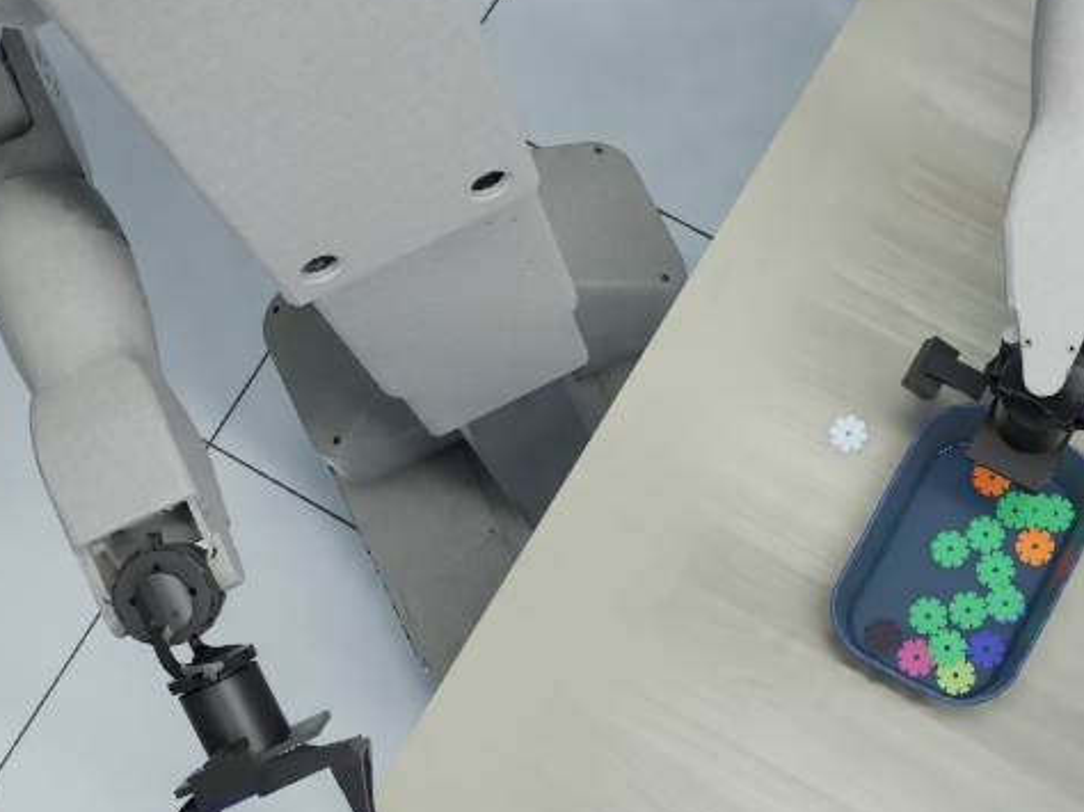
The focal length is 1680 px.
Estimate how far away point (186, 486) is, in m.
1.106
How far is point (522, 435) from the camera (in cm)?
170.9
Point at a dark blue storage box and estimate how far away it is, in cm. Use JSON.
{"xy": [943, 499], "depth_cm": 147.6}
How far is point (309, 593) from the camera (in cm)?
229.3
